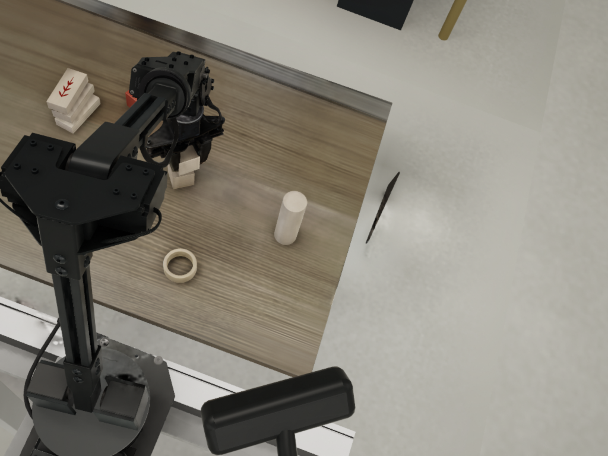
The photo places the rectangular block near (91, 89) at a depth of 86.3cm.
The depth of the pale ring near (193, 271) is 77.9cm.
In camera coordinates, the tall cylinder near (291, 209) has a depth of 75.3cm.
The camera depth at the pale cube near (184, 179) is 83.0cm.
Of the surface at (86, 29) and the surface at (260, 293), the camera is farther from the surface at (86, 29).
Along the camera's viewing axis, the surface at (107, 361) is 66.0cm out.
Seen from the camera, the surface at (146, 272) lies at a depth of 78.5cm.
